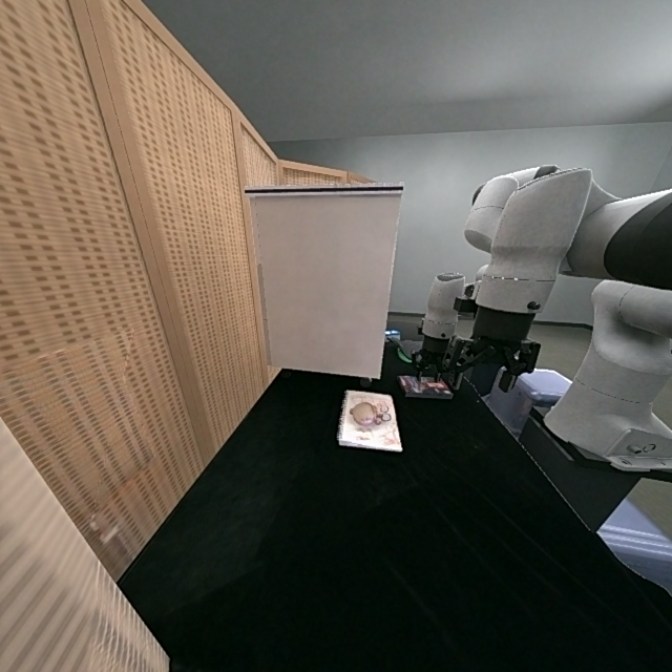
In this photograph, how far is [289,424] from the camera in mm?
540

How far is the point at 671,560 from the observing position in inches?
22.19

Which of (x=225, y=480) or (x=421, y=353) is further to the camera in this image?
(x=421, y=353)

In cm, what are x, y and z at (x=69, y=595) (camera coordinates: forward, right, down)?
(13.2, -17.2, 16.8)

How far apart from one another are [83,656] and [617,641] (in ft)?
1.757

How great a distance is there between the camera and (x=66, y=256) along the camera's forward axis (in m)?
0.389

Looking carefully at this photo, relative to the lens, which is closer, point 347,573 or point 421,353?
point 347,573

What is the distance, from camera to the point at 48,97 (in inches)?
13.92

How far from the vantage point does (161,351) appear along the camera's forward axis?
589mm

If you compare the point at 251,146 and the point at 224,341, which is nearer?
the point at 224,341

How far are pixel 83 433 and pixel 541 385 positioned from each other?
125.0cm

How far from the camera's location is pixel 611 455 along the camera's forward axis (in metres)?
0.444

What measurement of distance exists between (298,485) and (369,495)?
13.5cm

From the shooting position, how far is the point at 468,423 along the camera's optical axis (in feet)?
1.837

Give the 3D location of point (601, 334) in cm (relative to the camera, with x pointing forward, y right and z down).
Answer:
(45.0, 58.2, -0.3)

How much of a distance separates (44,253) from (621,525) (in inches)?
64.17

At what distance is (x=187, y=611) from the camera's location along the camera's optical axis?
25.5 centimetres
